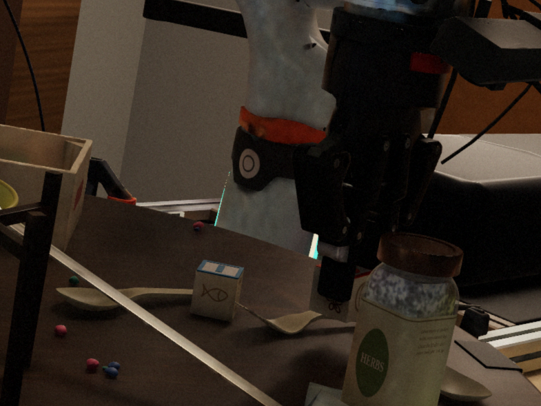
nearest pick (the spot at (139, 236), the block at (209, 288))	block at (209, 288)
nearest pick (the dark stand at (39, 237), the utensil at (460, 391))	dark stand
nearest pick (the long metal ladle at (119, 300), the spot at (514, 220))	long metal ladle at (119, 300)
